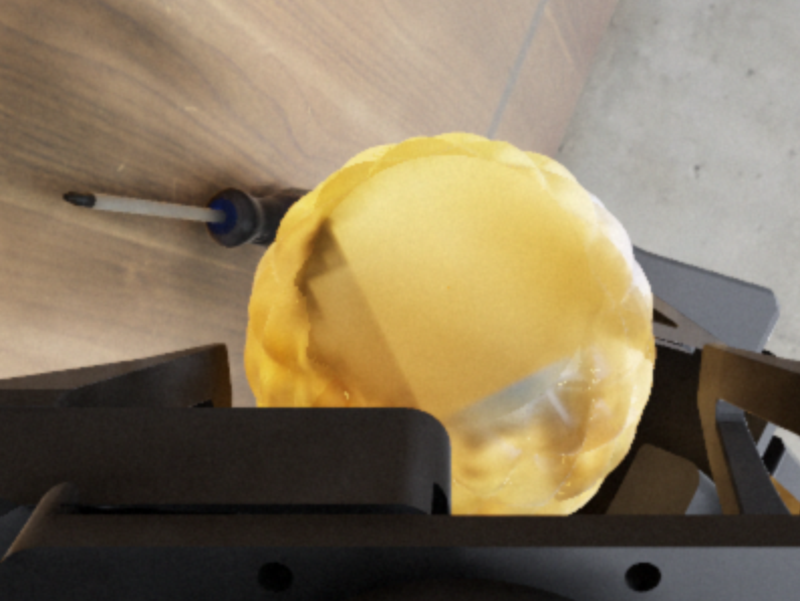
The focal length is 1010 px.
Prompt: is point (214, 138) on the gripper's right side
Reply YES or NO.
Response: NO

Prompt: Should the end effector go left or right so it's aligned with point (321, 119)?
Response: left

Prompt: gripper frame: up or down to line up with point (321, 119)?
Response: down

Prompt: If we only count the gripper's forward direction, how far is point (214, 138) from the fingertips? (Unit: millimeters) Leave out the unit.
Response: 272

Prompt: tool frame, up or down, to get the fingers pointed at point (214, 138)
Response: down

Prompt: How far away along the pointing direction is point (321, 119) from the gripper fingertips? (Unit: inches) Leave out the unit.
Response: 14

